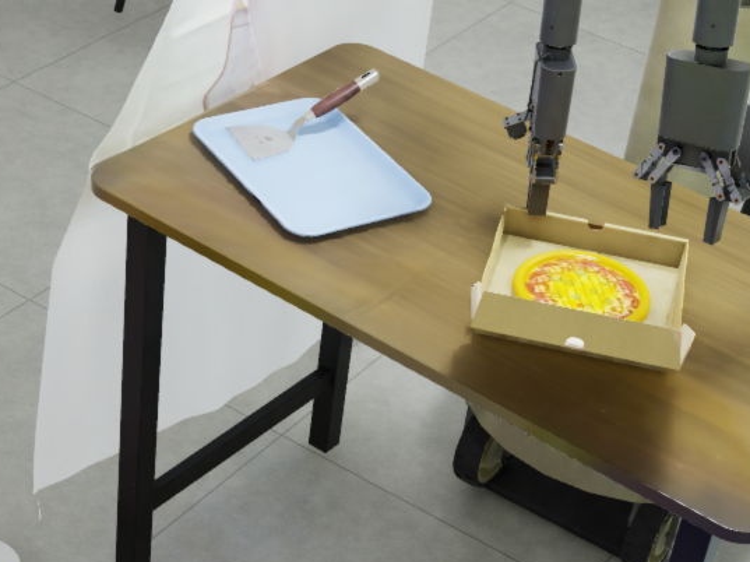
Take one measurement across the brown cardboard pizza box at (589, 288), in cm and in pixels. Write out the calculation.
Actual size ≈ 25.1 cm
Edges: (486, 267), (682, 307)
Apparent size = √((682 − 486)² + (307 − 267)²) = 200 px
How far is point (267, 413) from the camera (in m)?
2.947
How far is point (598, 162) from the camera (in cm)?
255.6
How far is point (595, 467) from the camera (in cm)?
204.5
